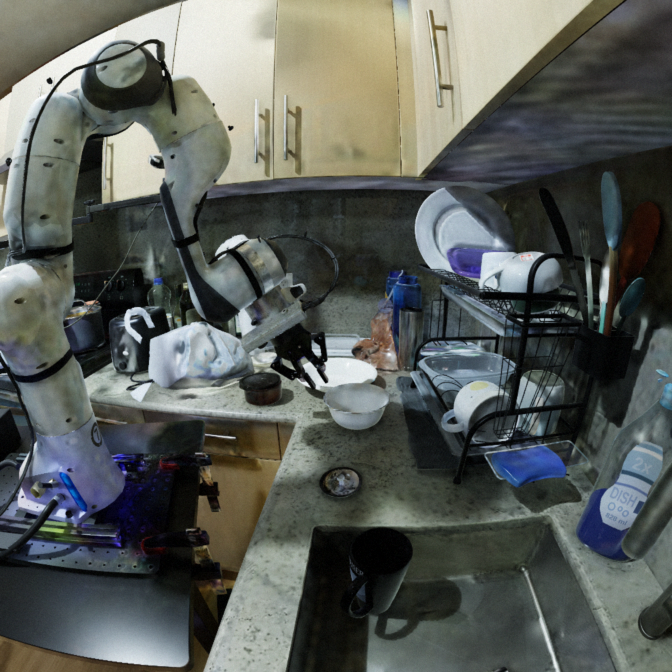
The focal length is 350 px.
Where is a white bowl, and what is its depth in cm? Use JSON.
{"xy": [356, 415], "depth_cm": 69.1}
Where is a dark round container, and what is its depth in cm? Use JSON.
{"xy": [272, 392], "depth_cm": 84.0}
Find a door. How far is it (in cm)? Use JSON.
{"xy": [430, 68], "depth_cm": 58.9}
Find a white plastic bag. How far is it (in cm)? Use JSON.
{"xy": [176, 357], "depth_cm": 89.1}
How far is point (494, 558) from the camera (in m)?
0.485
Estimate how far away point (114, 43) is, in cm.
26.1
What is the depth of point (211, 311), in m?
0.537
